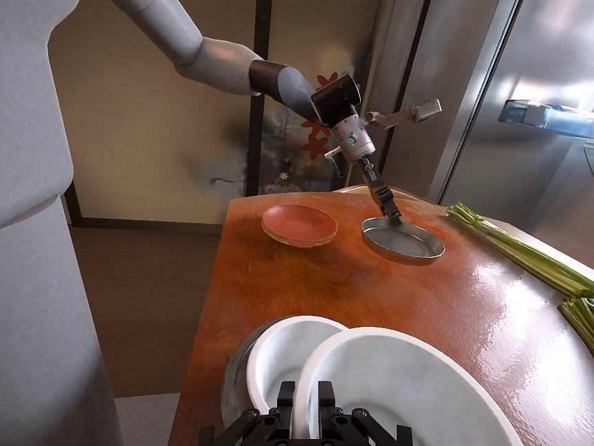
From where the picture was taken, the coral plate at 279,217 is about 57 cm away.
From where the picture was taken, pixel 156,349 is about 111 cm away.
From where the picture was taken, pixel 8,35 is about 20 cm away.
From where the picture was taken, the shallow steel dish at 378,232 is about 48 cm away.
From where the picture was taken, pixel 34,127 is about 23 cm away.
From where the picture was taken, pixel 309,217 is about 59 cm away.
